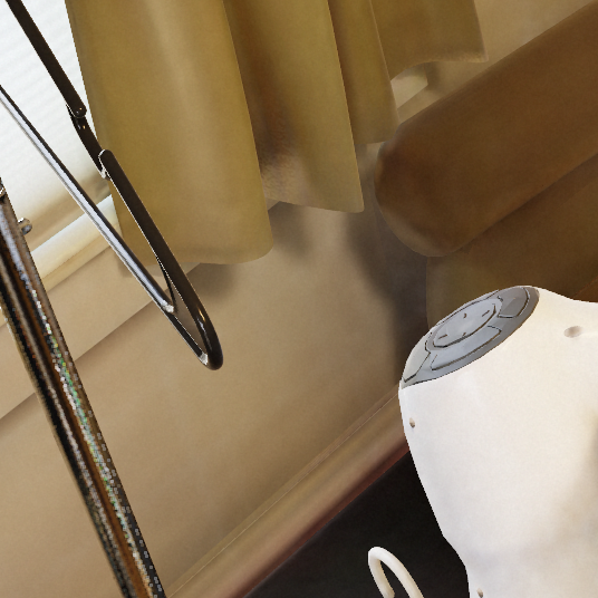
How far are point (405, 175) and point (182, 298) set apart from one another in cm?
149.9

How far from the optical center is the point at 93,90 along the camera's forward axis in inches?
75.65

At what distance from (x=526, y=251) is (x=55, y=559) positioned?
753 mm

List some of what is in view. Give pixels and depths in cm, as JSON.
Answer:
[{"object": "black clothes hanger", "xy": [198, 335], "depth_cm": 74.4}, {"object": "clothes rack", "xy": [0, 249], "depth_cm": 85.4}]

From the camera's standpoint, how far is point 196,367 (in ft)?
7.774

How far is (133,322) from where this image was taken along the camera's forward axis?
225.7cm

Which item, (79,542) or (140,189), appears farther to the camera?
(79,542)

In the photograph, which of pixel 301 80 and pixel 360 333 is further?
pixel 360 333

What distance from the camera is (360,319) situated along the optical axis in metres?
2.596

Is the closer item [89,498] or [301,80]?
[89,498]

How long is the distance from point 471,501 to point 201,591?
180.6 centimetres

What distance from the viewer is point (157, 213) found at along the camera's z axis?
6.730ft

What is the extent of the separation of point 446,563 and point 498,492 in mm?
1260

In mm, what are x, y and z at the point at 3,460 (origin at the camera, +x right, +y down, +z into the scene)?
(-375, 205, 2167)

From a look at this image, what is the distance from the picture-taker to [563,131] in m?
2.225

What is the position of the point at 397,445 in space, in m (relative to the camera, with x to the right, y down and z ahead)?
(0.158, 0.235, 2.717)

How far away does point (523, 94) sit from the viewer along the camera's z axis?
2.213 meters

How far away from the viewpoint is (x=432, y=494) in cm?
73.6
